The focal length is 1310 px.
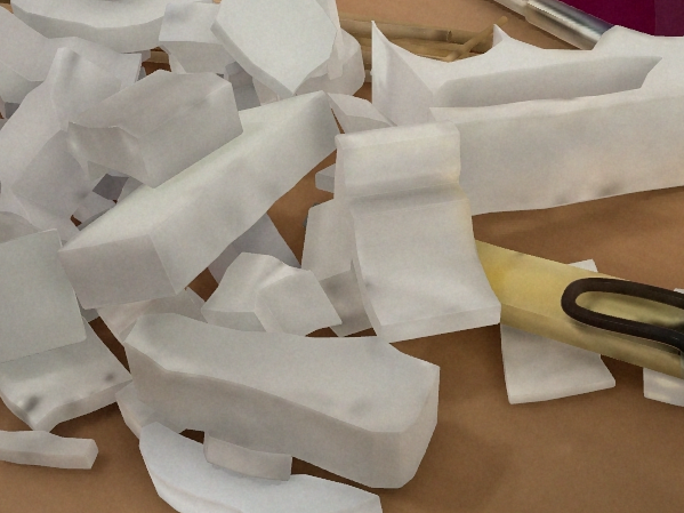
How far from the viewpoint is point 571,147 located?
344mm

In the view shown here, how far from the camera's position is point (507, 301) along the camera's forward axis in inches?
12.68

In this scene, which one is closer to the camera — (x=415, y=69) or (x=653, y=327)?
(x=653, y=327)

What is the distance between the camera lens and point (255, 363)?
0.970 feet

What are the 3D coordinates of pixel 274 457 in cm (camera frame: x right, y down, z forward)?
(-1.5, 4.5, 29.1)

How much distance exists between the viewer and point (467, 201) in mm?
324

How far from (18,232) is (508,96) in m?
0.143

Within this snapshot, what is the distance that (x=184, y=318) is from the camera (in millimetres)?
305

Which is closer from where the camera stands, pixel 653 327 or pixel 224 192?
pixel 653 327

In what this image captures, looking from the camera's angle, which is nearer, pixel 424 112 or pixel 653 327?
pixel 653 327

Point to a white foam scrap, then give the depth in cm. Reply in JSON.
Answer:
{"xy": [103, 258], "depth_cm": 30.4}

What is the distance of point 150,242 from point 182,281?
0.50 inches

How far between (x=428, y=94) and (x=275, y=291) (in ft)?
0.242

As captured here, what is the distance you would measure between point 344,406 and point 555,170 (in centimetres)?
9.9

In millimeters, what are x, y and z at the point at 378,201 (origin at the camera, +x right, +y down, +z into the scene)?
(9, -13, 323)

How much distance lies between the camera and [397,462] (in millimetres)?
291

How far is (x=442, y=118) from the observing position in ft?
1.098

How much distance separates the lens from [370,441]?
0.286 m
